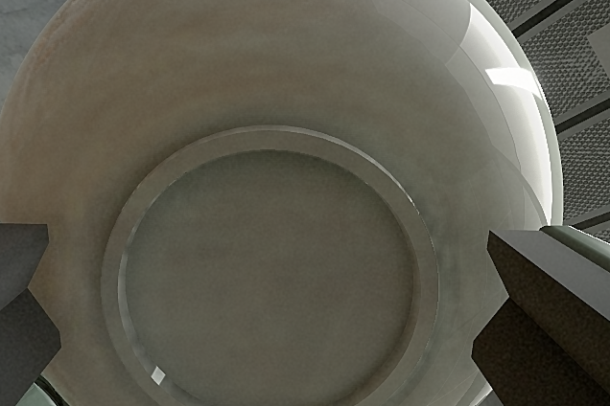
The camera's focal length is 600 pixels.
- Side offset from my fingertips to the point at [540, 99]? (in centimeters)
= right 5
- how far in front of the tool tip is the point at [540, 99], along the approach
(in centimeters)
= 3
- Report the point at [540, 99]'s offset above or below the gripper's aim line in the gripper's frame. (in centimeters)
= up 3
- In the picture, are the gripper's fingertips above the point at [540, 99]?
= no
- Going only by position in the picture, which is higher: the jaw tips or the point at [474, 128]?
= the point at [474, 128]
